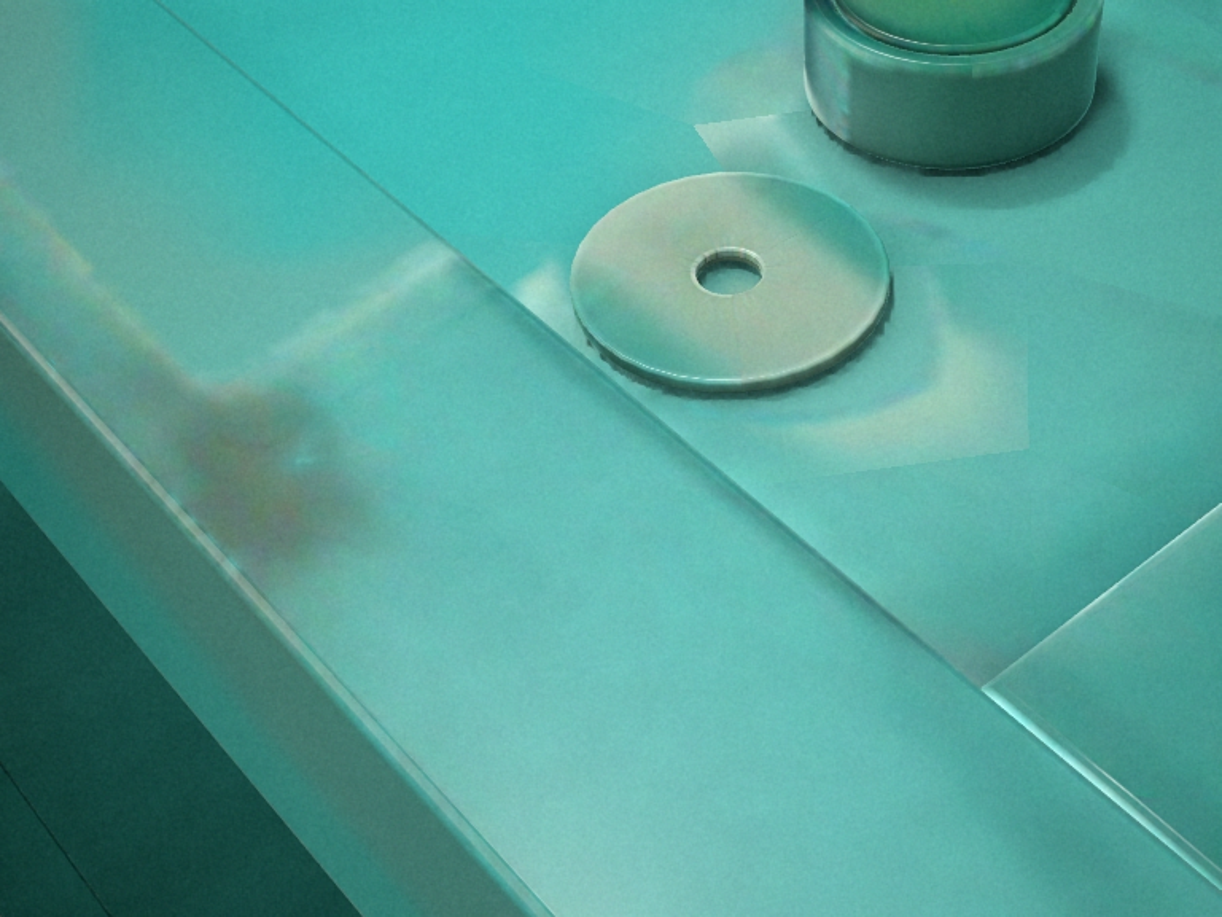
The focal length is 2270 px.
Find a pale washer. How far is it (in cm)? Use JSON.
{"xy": [657, 284], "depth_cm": 26.9}
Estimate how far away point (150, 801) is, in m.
1.100
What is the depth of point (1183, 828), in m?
0.204
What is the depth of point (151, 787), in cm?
110.6
